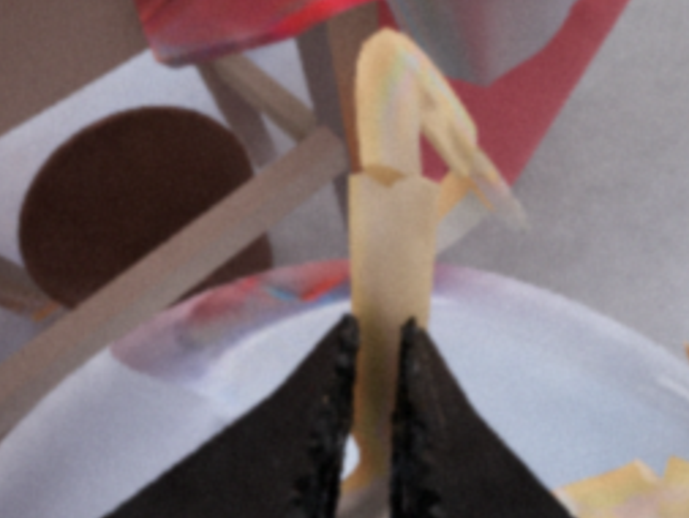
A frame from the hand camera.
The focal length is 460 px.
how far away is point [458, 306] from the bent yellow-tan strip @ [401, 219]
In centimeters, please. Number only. 8.8
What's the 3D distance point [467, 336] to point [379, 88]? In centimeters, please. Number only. 13.2
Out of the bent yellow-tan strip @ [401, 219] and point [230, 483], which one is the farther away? bent yellow-tan strip @ [401, 219]
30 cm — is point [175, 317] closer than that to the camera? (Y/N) Y
